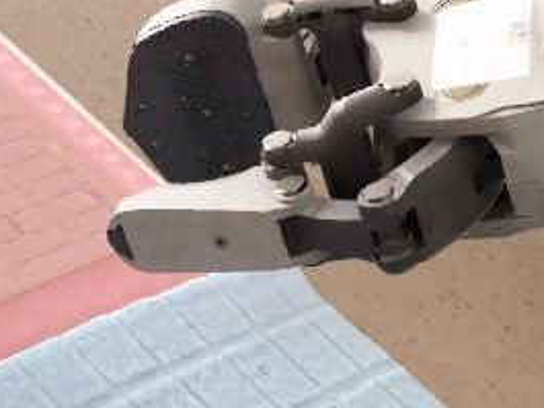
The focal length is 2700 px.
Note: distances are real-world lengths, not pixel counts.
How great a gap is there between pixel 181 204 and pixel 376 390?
1.072 feet

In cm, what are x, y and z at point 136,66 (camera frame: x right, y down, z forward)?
(-3.6, -3.7, 72.2)

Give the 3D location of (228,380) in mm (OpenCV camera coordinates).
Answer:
(-15, 61, 937)

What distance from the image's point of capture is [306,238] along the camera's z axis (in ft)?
2.203

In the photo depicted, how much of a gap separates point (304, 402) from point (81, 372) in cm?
10.1

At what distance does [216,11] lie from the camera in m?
0.715

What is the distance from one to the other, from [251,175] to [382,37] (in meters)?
0.054

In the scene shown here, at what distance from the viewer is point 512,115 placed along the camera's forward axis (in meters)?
0.658

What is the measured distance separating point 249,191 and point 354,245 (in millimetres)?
31

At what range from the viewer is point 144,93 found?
72.7cm

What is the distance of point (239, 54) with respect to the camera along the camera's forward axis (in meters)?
0.719

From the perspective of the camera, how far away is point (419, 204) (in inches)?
25.85

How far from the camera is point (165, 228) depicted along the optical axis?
2.235 feet

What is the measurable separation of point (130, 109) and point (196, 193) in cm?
6.0

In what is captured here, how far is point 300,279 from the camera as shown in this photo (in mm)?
1026

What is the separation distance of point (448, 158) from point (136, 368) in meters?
0.272

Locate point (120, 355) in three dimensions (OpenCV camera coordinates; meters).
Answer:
(-0.051, 0.051, 0.909)

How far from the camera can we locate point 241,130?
73.4 cm
